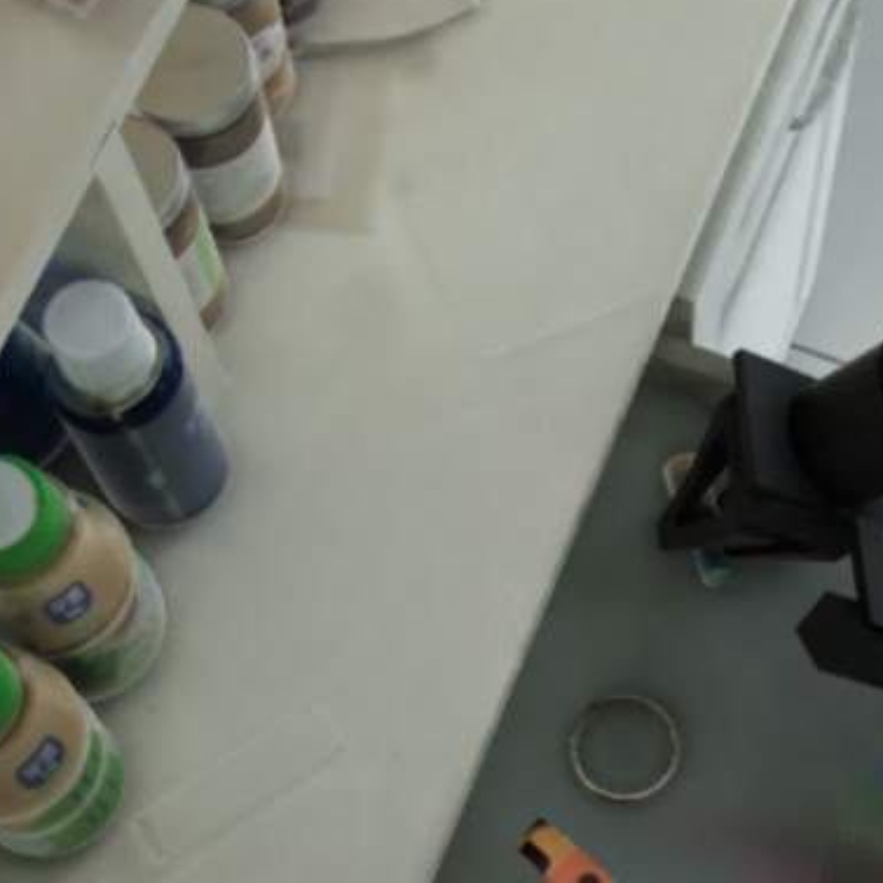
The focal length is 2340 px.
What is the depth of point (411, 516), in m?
1.00
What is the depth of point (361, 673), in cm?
97.5
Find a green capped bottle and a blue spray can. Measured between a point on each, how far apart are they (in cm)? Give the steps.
Green capped bottle: pixel (45, 792), depth ~ 85.9 cm
Blue spray can: pixel (155, 460), depth ~ 92.7 cm
Gap in the image plane ~ 12.1 cm
Depth gap = 92.7 - 85.9 = 6.8 cm
Total distance = sqrt(gap in the image plane**2 + depth gap**2) = sqrt(12.1**2 + 6.8**2) = 13.9 cm
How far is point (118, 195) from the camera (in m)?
0.83
